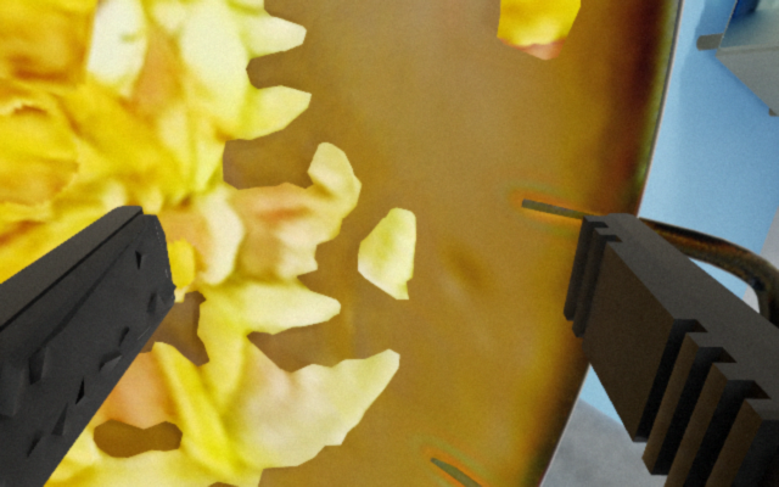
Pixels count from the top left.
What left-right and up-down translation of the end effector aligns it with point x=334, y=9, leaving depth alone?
18mm left and 31mm up.
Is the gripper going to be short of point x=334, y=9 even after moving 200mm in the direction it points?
No.
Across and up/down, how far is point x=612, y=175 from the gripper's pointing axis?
69mm right and 14mm down.
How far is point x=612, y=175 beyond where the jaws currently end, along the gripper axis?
~80mm.
